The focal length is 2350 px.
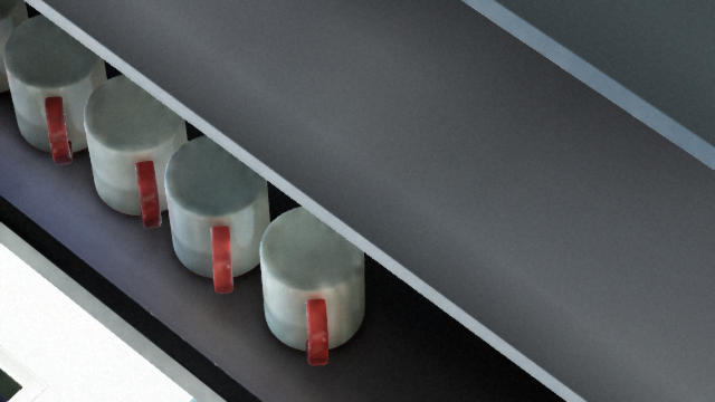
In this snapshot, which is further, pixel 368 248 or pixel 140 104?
pixel 140 104

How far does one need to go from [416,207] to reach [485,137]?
73mm

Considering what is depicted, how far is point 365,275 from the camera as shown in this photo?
1942mm

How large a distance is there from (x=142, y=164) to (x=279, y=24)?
301 mm

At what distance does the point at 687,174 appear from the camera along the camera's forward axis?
5.148ft

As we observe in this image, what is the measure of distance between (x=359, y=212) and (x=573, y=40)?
403 millimetres

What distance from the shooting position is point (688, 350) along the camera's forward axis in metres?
1.494

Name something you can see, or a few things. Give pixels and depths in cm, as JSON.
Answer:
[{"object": "mug", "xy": [332, 278], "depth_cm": 182.9}]

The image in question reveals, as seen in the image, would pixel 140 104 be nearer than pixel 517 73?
No

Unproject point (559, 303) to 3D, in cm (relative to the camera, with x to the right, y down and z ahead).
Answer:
(13.0, 6.6, 151.5)

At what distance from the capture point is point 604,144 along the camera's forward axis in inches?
62.35

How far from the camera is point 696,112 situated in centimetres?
115.2

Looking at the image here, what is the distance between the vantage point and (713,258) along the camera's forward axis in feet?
5.027

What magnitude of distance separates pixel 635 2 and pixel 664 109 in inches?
2.67

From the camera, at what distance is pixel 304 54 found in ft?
5.345

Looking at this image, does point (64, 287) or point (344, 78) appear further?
point (64, 287)

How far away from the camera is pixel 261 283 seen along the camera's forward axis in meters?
1.939

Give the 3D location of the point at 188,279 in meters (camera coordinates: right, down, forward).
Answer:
(-0.140, 0.065, 1.941)
